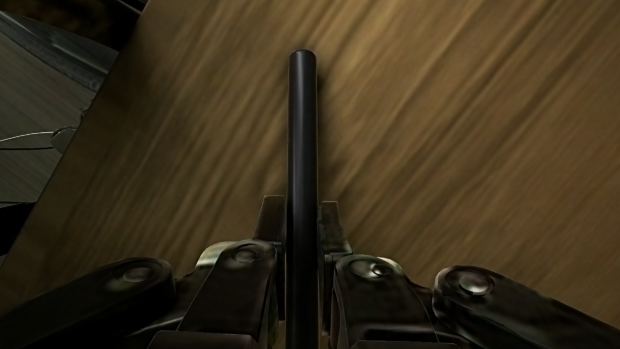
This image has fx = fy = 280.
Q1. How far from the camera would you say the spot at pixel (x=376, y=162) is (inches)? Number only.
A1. 4.8

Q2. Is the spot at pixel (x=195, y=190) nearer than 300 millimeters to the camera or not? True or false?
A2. true

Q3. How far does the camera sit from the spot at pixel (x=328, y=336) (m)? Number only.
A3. 0.135

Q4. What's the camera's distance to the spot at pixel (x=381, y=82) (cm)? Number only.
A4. 11.9

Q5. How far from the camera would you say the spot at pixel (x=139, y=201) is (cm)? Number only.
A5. 13.3

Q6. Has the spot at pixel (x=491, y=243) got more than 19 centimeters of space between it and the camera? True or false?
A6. false

